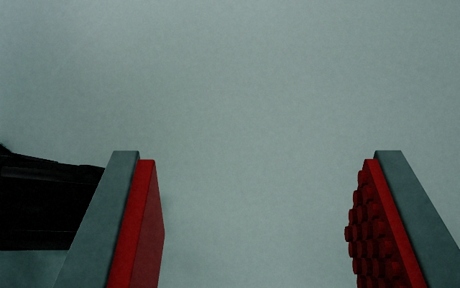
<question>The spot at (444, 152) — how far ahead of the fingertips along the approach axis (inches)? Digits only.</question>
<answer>2.4</answer>
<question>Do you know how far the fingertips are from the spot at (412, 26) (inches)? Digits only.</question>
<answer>4.3</answer>
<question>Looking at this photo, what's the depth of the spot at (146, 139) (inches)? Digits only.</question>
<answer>9.5</answer>
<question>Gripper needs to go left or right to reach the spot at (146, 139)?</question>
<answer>left</answer>
